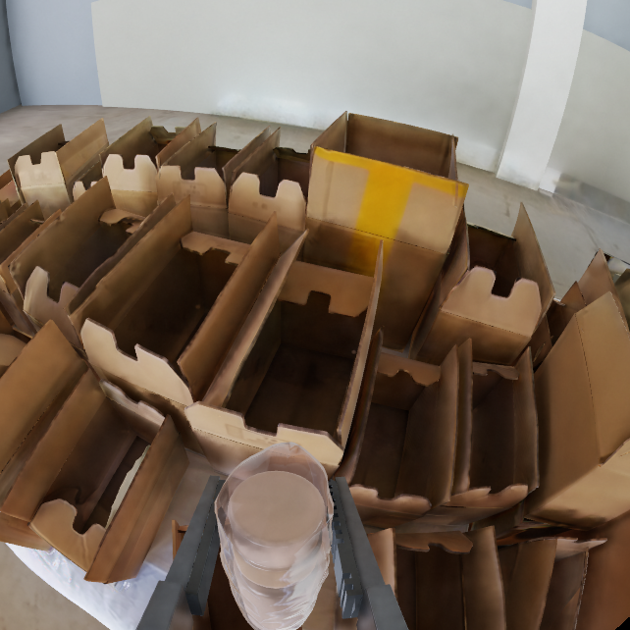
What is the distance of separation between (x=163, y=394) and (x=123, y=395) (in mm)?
47

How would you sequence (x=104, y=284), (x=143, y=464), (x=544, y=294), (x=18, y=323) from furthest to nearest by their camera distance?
1. (x=18, y=323)
2. (x=544, y=294)
3. (x=104, y=284)
4. (x=143, y=464)

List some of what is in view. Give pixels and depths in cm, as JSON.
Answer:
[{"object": "pale pinkish cylinder", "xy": [290, 496], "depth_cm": 9.2}]

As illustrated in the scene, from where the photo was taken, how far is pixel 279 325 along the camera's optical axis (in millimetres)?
501

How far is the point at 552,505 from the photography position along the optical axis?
0.776ft

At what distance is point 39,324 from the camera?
0.31 m

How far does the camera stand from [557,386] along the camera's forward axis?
30.3 centimetres

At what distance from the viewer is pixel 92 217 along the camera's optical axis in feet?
1.35

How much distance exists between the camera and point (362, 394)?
0.33 meters

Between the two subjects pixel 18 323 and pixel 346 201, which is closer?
pixel 346 201

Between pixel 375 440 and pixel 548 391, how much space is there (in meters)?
0.23

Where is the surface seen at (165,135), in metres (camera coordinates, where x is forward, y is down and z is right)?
(0.624, -0.376, -0.321)

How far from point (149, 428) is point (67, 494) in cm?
12.4

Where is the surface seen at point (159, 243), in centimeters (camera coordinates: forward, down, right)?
(36.4, -7.7, -17.8)

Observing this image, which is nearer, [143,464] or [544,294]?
[143,464]

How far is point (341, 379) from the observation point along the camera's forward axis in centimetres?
50.7

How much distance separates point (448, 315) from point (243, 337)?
0.24m

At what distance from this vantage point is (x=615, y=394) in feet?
0.69
